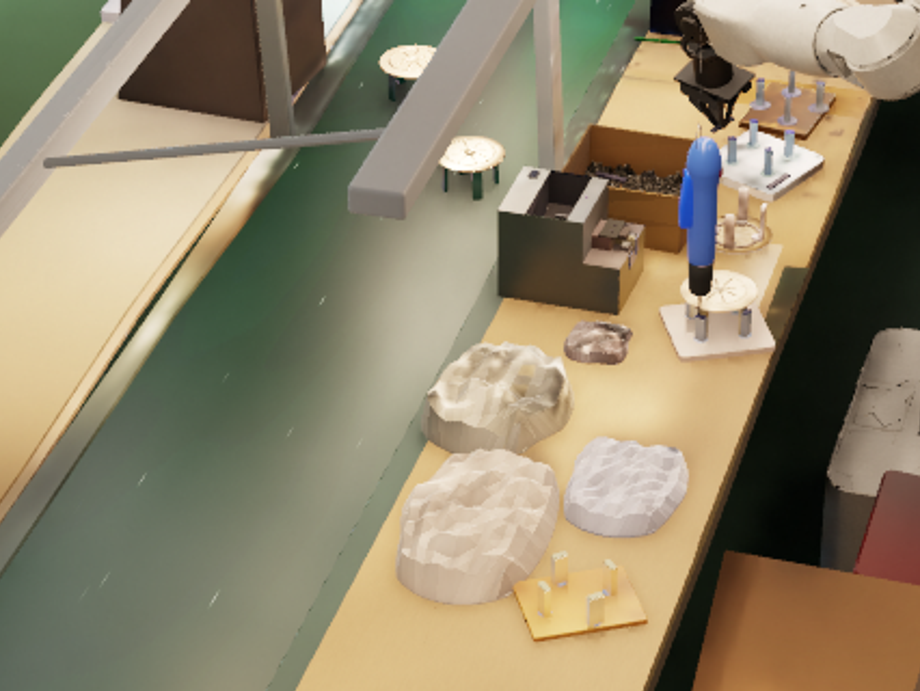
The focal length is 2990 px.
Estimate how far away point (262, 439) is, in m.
4.077
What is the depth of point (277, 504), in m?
3.957
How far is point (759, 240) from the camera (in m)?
4.436
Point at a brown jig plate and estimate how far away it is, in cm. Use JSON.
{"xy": [789, 109], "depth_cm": 468.5}
